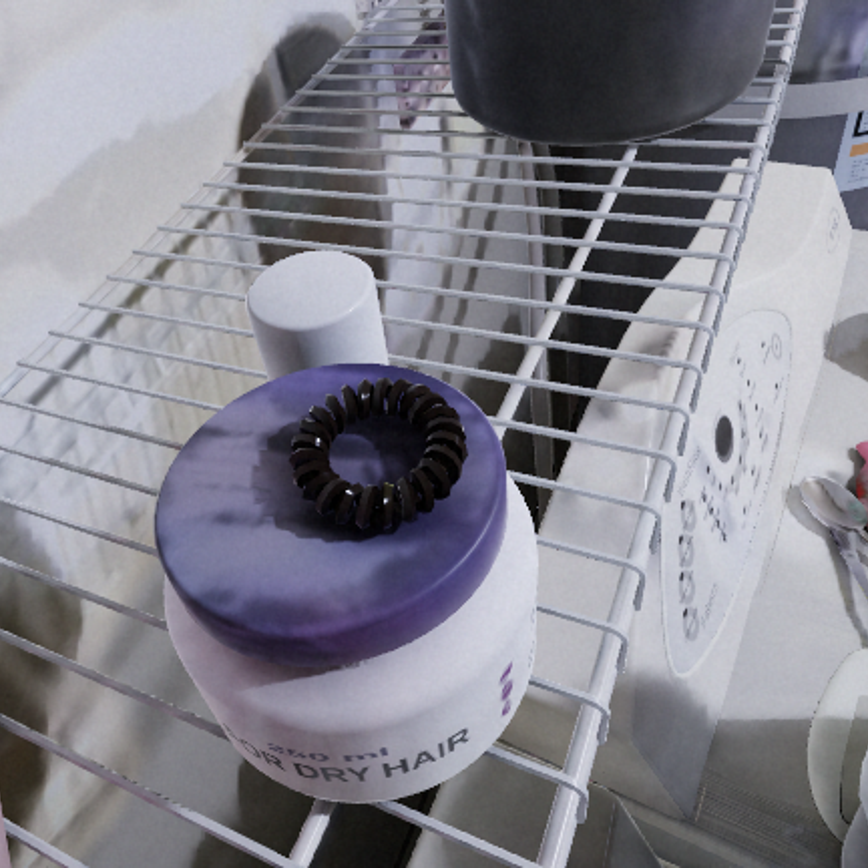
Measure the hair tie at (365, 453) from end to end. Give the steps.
True size: about 4.1 cm
Edge pixels: (293, 453), (467, 453)
Size in pixels = 467 - 293 = 174 px
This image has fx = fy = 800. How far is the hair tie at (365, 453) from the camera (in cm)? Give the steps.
Depth = focal length * true size / size in pixels = 800 * 4.1 / 174 = 18.9 cm
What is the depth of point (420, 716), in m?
0.190
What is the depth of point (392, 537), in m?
0.184
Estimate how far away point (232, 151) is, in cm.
54.1
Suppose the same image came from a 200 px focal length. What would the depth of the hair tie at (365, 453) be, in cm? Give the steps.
Depth = focal length * true size / size in pixels = 200 * 4.1 / 174 = 4.7 cm
